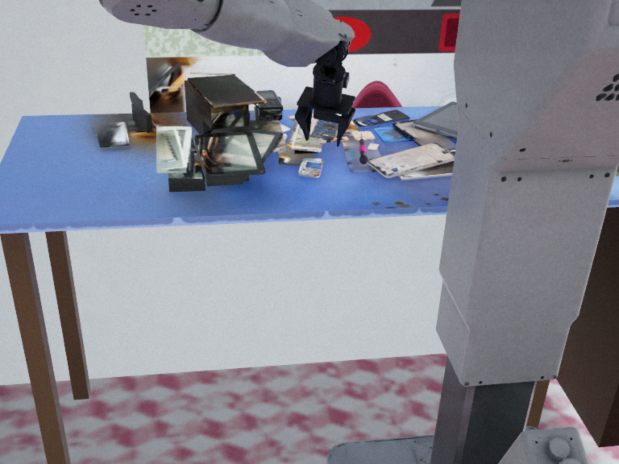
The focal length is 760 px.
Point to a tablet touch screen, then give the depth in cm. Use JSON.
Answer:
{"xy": [213, 151], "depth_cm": 149.2}

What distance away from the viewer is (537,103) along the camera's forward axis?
2.895ft

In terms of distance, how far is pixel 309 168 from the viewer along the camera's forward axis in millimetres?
1504

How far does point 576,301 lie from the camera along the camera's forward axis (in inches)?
45.91

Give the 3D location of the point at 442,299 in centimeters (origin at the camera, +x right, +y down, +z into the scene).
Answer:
(22.7, 11.5, 130.4)

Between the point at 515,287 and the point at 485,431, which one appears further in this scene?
the point at 485,431

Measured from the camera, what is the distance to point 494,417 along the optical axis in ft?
4.253

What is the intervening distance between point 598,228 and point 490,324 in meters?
0.213

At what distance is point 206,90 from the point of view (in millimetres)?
1604

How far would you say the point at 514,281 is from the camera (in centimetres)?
112.8

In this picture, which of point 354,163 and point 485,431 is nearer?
point 485,431

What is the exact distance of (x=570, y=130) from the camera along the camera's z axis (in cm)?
93.2

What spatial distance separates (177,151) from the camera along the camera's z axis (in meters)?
1.484

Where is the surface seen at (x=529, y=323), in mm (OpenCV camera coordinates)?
(339, 141, 1175)

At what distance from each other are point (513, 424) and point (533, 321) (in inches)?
9.38

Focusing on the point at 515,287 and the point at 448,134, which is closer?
the point at 515,287

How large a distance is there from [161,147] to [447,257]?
614 millimetres

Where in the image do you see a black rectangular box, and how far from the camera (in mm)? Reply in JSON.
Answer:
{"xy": [224, 84], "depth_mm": 1636}

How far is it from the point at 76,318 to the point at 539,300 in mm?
1228
